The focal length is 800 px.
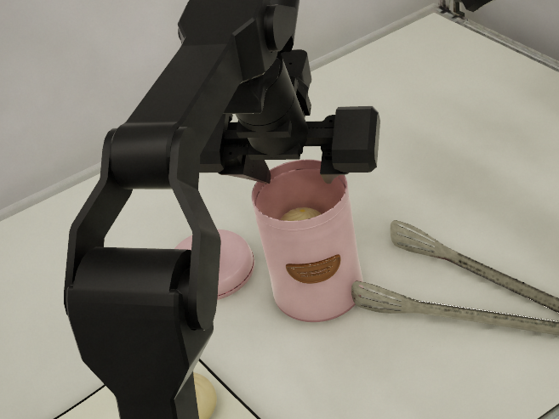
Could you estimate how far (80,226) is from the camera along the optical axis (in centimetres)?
47.1

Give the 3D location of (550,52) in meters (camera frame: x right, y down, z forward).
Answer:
(0.444, -0.258, 1.317)

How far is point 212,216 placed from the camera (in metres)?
1.083

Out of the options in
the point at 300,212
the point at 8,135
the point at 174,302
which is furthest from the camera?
the point at 8,135

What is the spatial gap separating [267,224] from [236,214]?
24.9 cm

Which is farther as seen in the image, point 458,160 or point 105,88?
point 105,88

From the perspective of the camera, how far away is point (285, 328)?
2.987 ft

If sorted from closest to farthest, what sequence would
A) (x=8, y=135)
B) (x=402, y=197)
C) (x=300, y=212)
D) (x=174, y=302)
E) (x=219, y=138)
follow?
(x=174, y=302), (x=219, y=138), (x=300, y=212), (x=402, y=197), (x=8, y=135)

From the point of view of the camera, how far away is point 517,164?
105.9 cm

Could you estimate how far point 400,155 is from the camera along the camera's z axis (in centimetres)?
111.4

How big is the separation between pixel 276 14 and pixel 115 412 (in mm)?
469

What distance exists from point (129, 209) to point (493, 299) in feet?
1.691

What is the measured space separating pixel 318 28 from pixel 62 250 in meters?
0.574

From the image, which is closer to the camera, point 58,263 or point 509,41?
point 58,263

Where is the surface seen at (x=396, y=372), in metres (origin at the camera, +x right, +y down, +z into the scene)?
(0.123, 0.172, 0.839)

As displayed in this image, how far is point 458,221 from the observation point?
3.269 ft

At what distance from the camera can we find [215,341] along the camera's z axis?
2.997 ft

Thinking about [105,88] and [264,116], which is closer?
[264,116]

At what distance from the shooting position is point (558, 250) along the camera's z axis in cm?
93.2

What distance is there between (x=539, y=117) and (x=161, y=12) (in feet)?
1.857

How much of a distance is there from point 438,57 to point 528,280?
50.5 centimetres

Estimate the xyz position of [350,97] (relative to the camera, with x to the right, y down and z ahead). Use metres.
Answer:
(0.111, -0.175, 1.245)

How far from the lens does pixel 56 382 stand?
90.6cm
